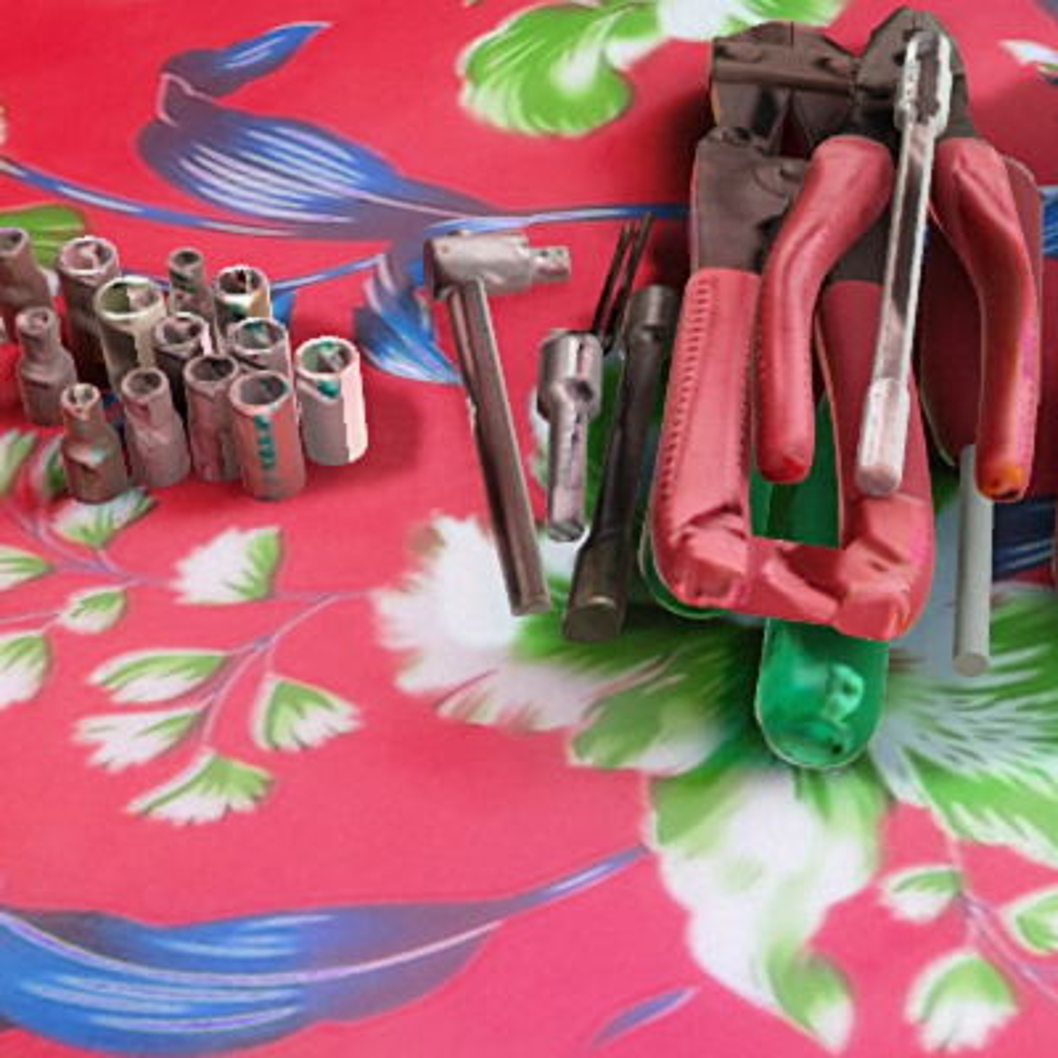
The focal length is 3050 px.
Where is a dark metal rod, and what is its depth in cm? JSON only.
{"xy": [612, 517], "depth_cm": 58.9}
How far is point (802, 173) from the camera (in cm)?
63.8
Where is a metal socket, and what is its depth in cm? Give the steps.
Pixel: (257, 448)
Endpoints: (256, 370), (278, 502)
Size in the image = √((278 - 256)² + (502 - 370)²) = 134 px
Physical size ≈ 2.7 cm
Depth = focal length × physical size / size in the image = 3050 × 2.7 / 134 = 61.5 cm
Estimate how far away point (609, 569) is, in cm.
57.7
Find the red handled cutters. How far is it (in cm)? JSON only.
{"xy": [1009, 339], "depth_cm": 56.9}
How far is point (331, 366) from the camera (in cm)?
61.0
